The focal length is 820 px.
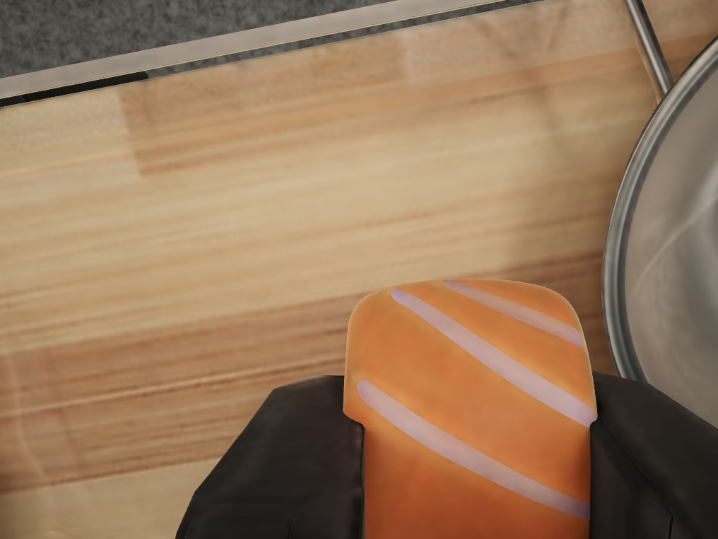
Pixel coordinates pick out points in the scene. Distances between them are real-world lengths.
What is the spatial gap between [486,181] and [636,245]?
0.03m

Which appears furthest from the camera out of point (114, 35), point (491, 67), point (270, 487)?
point (114, 35)

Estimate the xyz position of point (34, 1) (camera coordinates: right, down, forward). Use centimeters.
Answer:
(-28.4, -23.4, 71.7)

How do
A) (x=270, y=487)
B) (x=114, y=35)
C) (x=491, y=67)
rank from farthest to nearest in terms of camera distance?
(x=114, y=35)
(x=491, y=67)
(x=270, y=487)

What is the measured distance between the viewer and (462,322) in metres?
0.09

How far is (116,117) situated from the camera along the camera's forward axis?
0.15m

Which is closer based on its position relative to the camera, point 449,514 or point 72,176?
point 449,514

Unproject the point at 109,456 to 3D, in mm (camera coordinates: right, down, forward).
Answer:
(-52, 39, 173)

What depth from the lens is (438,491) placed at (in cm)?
8.8

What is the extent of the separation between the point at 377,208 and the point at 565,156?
0.121 feet

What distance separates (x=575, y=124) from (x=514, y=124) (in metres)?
0.01

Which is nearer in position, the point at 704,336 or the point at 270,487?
the point at 270,487

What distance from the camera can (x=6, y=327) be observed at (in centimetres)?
16.5

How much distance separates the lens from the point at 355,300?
164mm

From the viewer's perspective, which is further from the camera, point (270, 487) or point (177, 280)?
point (177, 280)

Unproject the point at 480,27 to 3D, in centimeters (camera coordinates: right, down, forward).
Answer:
(2.2, -4.4, 15.0)

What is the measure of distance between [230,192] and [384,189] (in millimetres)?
30

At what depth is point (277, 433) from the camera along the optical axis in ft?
0.29

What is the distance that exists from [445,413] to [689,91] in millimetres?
67

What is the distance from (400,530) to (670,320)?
89mm

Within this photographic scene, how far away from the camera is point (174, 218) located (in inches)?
6.26

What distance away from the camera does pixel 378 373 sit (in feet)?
0.30

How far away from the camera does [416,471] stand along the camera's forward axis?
0.09 metres
